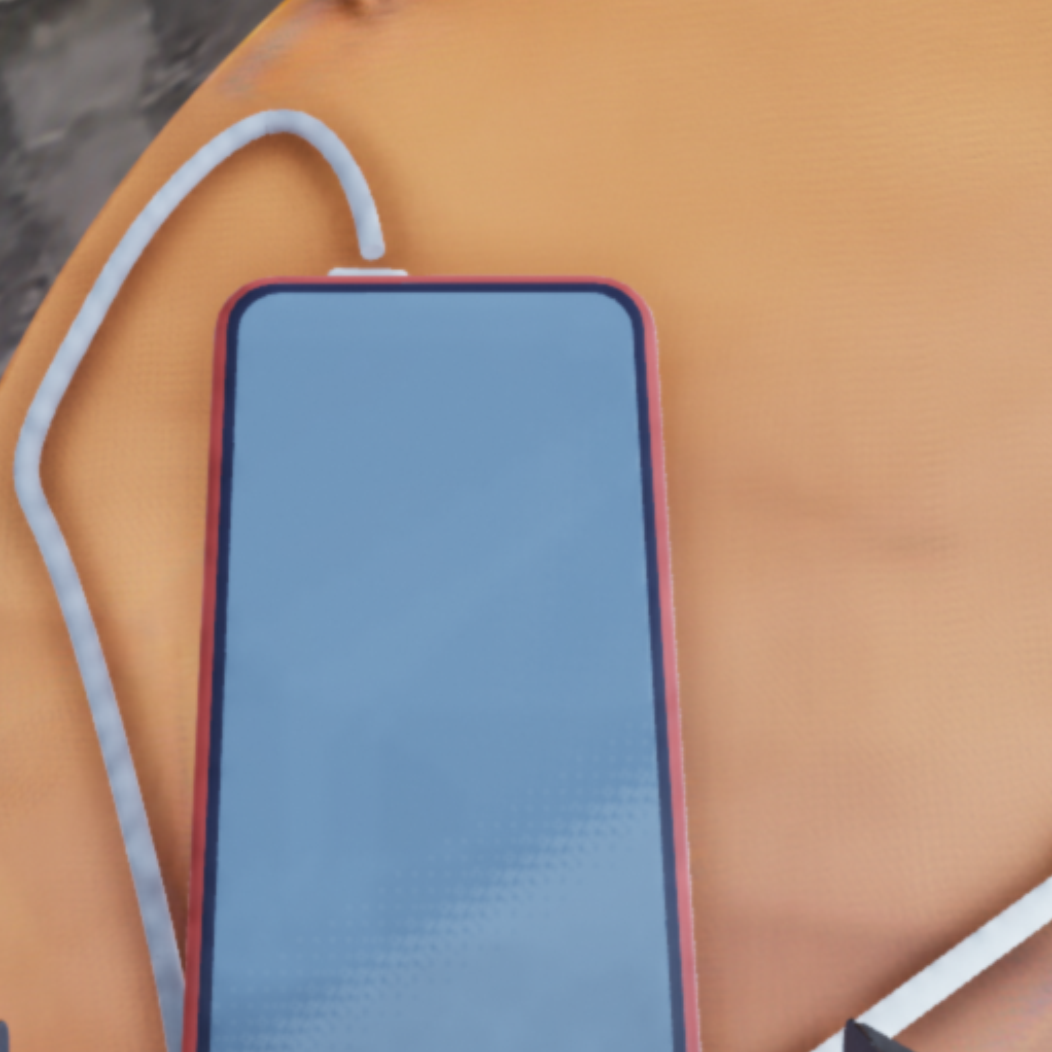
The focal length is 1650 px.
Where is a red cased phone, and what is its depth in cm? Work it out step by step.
Location: (488, 478)
Endpoints: (197, 715), (678, 715)
Size in the image = 678 - 197 = 481 px
True size ≈ 7.7 cm
Depth = focal length * true size / size in the image = 1650 * 7.7 / 481 = 26.4 cm
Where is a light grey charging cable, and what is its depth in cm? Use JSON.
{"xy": [27, 460], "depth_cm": 31.7}
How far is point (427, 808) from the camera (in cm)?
25.7
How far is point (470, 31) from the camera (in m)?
0.359
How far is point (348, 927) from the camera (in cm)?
25.1
